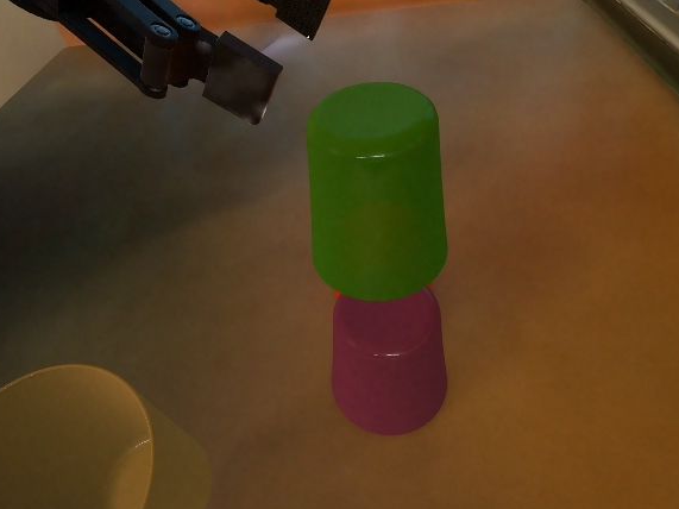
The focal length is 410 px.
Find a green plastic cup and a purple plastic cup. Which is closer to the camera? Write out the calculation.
Green plastic cup: pixel (396, 164), depth ~ 16.1 cm
Purple plastic cup: pixel (400, 354), depth ~ 19.8 cm
Compare the depths: 16.1 < 19.8
Closer to the camera: green plastic cup
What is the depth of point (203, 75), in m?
0.121
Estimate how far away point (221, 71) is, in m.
0.117
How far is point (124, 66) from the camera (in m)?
0.111
